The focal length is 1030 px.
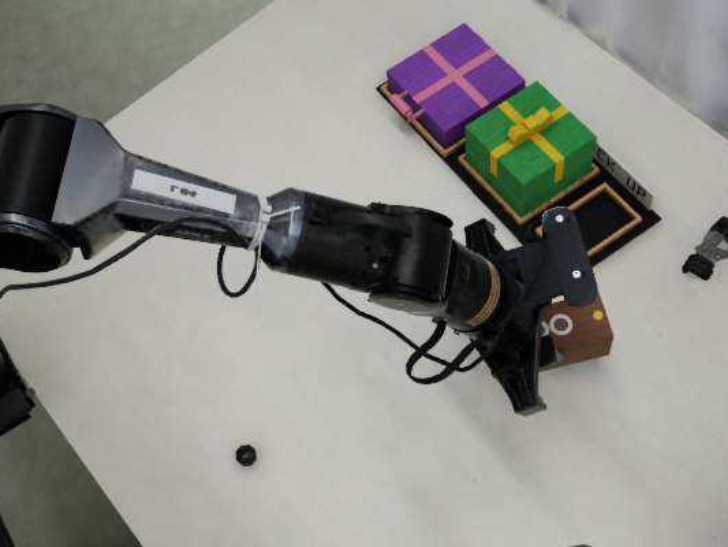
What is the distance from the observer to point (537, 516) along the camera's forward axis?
880 millimetres

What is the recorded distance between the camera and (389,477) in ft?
2.986

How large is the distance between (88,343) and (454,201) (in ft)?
1.287

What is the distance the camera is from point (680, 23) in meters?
1.001

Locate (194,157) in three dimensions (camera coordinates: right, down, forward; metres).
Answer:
(-0.183, -0.125, 1.107)

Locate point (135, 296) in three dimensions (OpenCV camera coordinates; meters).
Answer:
(-0.230, 0.023, 1.029)

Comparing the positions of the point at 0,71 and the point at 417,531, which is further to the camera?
the point at 0,71

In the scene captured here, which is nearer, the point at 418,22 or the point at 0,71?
the point at 418,22

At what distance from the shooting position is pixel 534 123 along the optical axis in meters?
0.980

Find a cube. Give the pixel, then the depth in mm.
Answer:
(549,144), 984 mm

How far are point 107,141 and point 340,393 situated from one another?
0.391 metres

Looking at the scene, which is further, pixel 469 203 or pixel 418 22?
pixel 418 22

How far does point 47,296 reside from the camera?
104.0 centimetres

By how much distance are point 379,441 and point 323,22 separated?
0.512 meters

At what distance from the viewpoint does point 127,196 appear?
2.075 ft

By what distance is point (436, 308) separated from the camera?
0.696 m

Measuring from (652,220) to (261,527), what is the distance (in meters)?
0.471

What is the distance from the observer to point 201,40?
2203 millimetres
